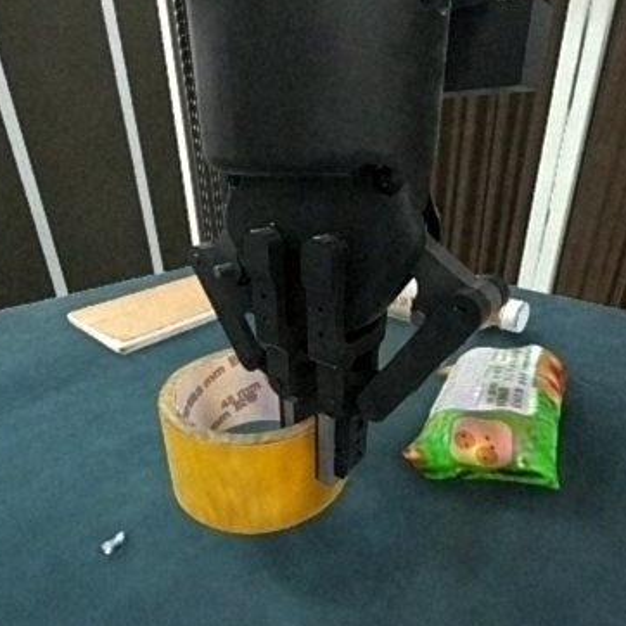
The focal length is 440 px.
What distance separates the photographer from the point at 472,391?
0.301 m

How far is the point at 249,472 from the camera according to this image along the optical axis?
170 millimetres

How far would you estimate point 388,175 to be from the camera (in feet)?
0.410

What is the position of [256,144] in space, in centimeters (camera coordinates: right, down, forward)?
(-1.5, -4.3, 11.6)

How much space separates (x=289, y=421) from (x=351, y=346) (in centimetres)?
5.0

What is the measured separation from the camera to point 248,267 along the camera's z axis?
15.8 cm

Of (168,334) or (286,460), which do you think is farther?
(168,334)

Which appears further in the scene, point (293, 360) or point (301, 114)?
point (293, 360)

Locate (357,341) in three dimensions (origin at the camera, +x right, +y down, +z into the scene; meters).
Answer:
(0.015, 0.011, 0.156)

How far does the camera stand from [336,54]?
0.106m

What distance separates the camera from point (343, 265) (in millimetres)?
139

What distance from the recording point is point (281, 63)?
4.23 inches

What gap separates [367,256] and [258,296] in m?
0.047

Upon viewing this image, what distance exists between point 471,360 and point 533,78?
0.749ft

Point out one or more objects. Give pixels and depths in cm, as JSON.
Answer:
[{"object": "yellow tape roll", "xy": [242, 466], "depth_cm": 16.9}, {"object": "notebook", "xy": [134, 327], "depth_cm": 49.2}]

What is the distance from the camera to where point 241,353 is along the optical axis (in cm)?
18.8

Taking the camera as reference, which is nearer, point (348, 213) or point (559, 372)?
point (348, 213)

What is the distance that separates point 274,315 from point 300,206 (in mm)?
40
